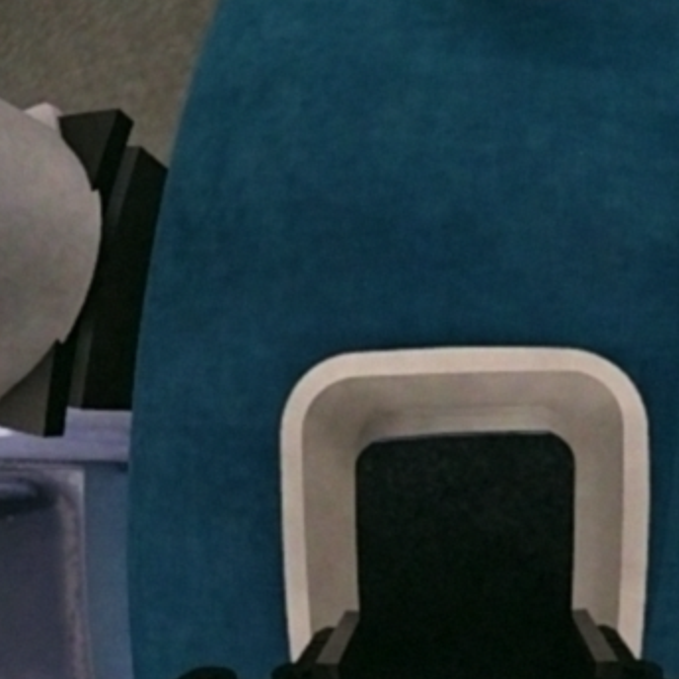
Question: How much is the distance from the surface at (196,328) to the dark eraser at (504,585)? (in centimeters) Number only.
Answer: 18.4

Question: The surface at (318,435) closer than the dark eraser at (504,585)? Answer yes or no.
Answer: No.

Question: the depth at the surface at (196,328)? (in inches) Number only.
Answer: 10.2

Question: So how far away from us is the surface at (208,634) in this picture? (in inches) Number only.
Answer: 9.3

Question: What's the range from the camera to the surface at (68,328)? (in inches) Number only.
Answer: 10.4

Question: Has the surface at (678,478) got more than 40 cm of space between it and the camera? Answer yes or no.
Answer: No.

